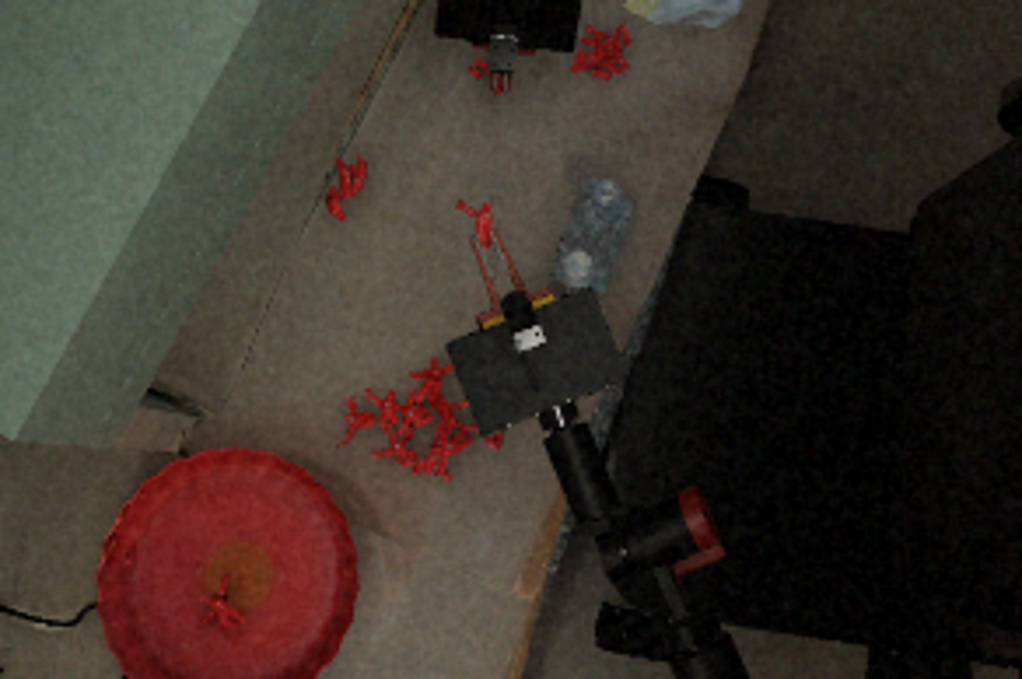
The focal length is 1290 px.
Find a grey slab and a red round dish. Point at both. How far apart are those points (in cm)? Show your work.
Grey slab: at (586, 218), depth: about 132.9 cm
Red round dish: at (222, 523), depth: about 128.5 cm
Offset across the image: about 47.7 cm
Depth offset = 132.9 - 128.5 = 4.4 cm
Straight-line distance = sqrt(offset across the image^2 + depth offset^2) = sqrt(47.7^2 + 4.4^2) = 47.9 cm
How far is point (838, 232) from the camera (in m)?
1.77
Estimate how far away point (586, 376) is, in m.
1.13
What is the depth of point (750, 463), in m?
1.71
